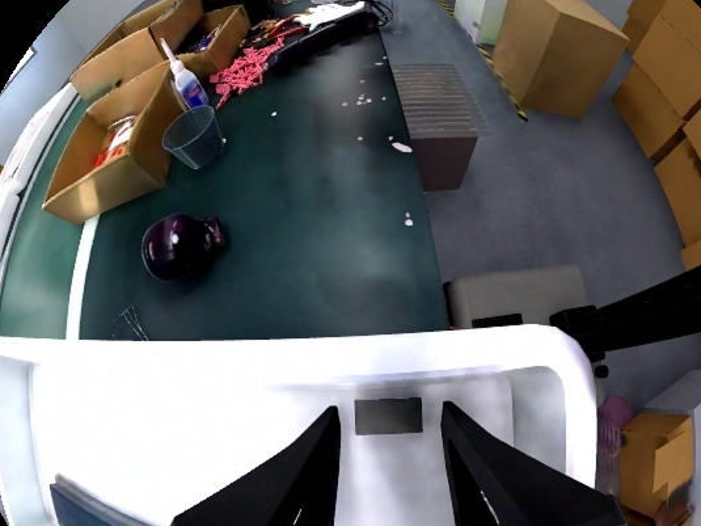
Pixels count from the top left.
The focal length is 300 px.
the cardboard box at pixel 88,182 horizontal offset from tool tip - left: 331 mm
distance camera to the cardboard box at pixel 88,182 - 200 mm
fingertip plane to the dark grey rectangular block at pixel 383,416 - 6 mm
claw alignment to the dark grey rectangular block at pixel 383,416 - left: 3 mm / down: 6 mm
end effector tip to the clear plastic cup at pixel 195,142 distance - 294 mm
hand lateral shift for the point at 239,175 - left: 146 mm
in-plane offset from the gripper's centerline to the point at 201,252 - left: 152 mm / up: 39 mm
